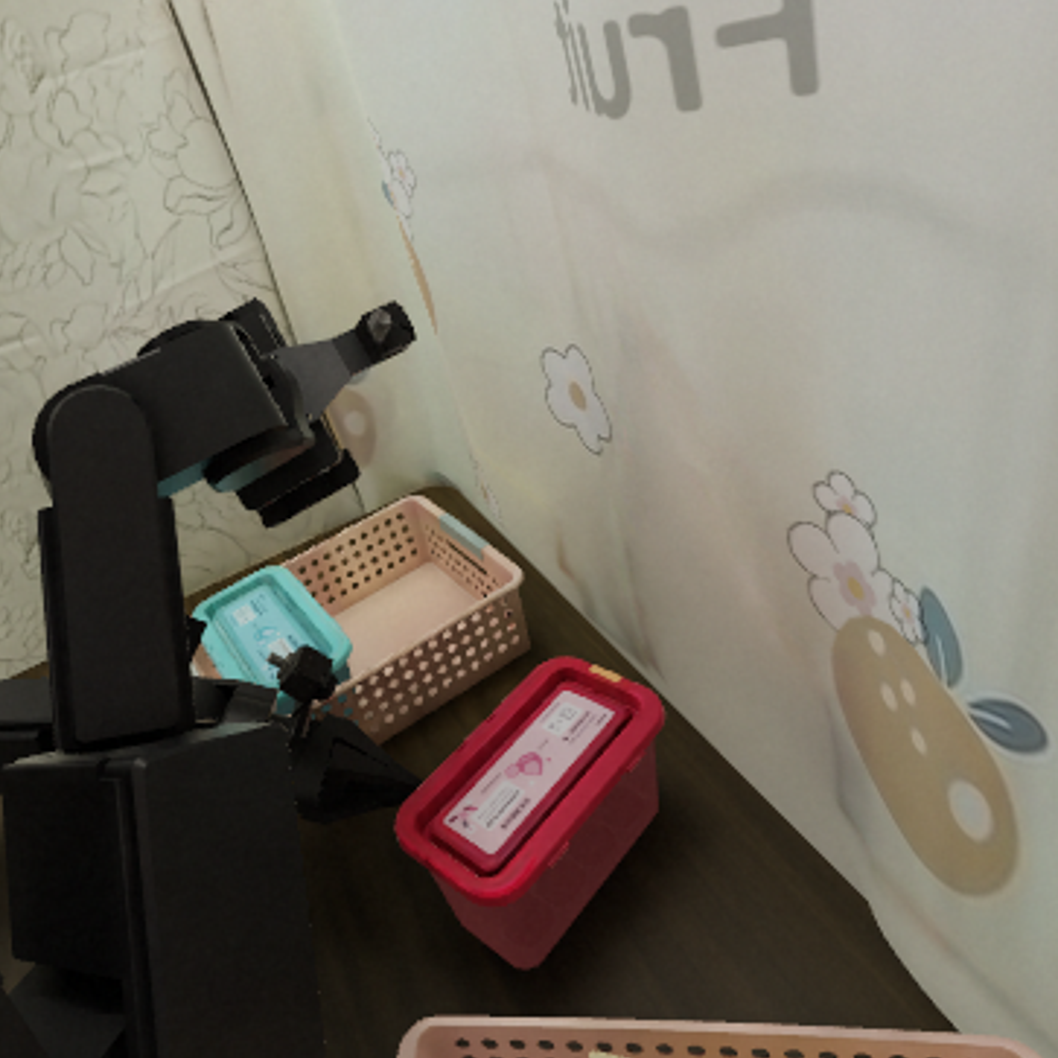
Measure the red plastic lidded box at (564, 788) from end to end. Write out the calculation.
Actual size ≈ 18.8 cm
Endpoints: (449, 904), (656, 696)
Size in the image = √((656 − 449)² + (904 − 696)²) = 293 px
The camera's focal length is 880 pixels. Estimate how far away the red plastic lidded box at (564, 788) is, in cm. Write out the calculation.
Depth = focal length × actual size ÷ size in the image = 880 × 18.8 ÷ 293 = 56.5 cm
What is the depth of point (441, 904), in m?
0.613
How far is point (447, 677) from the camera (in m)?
0.764
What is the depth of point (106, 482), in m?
0.375
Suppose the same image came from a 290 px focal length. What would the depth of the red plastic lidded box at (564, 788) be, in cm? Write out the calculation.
Depth = focal length × actual size ÷ size in the image = 290 × 18.8 ÷ 293 = 18.6 cm
